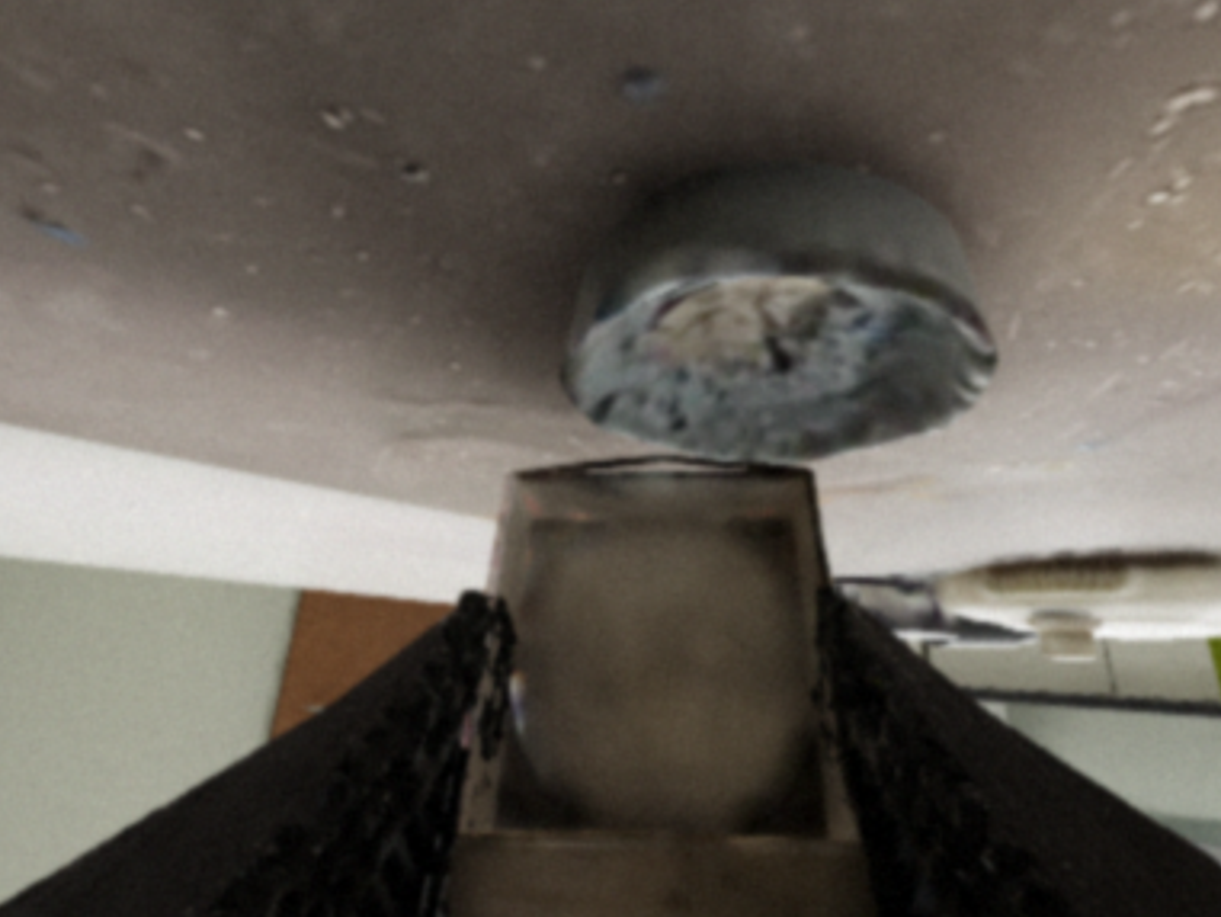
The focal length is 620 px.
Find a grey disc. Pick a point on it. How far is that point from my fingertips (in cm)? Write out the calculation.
Where the fingertips would meet: pixel (658, 625), depth: about 9.9 cm
Grey disc: pixel (732, 331), depth: about 8.4 cm
Forward = object depth - fingertip depth = 8.4 - 9.9 = -1.5 cm
Right of the fingertips: about 0.9 cm
Down from the fingertips: about -4.4 cm
Straight-line distance = sqrt(forward^2 + right^2 + down^2) = sqrt((-1.5)^2 + 0.9^2 + (-4.4)^2) = 4.7 cm
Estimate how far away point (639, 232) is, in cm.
6.1
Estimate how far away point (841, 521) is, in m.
0.191
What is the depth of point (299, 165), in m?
0.061
